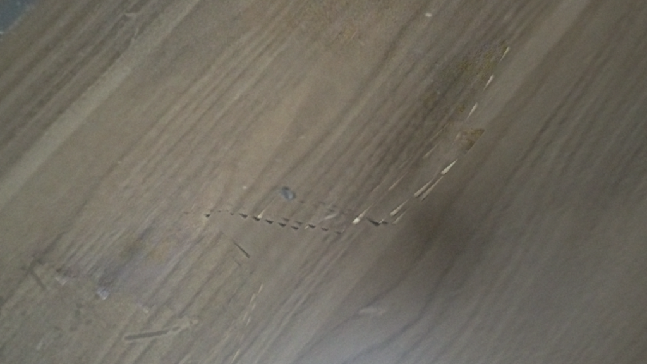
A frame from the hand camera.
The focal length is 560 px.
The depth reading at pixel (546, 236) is 0.292 m.
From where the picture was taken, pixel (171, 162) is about 0.311 m away.
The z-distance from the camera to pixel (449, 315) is 0.285 m.
